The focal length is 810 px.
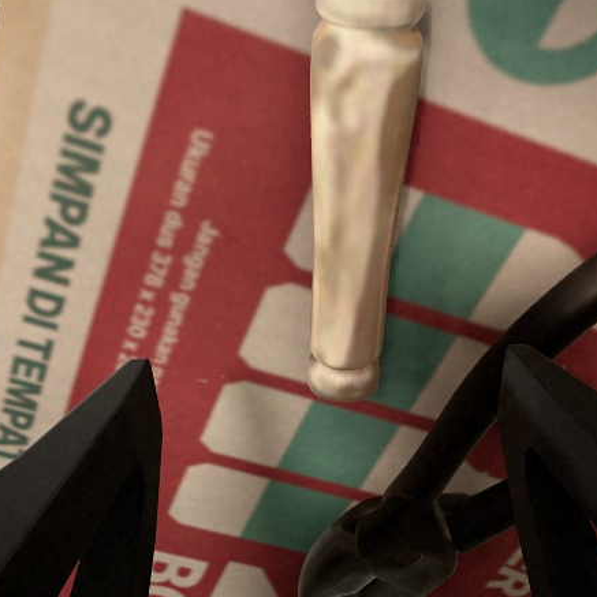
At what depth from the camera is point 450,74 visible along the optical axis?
0.138m

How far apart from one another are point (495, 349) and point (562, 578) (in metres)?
0.073

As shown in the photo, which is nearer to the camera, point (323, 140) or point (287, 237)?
point (323, 140)

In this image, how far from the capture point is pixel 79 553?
0.266 feet

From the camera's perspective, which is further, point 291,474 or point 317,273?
point 291,474

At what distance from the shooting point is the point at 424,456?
7.14 inches

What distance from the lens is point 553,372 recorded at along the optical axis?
10.1cm

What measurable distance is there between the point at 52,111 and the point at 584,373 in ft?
0.398

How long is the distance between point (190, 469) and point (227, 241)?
6.5 cm

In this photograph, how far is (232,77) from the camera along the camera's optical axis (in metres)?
0.138

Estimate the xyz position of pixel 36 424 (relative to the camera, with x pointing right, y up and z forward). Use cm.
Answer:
(-6.0, -2.9, 18.4)

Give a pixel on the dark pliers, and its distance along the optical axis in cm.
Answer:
(411, 525), 19.0 cm

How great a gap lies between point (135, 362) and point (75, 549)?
0.035 metres

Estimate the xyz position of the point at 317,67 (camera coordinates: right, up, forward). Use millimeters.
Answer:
(3, 35, 124)

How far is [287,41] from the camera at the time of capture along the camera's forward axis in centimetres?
13.4

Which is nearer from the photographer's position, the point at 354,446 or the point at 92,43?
the point at 92,43

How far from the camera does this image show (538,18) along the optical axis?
133 millimetres

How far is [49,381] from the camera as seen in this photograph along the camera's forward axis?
0.579 ft
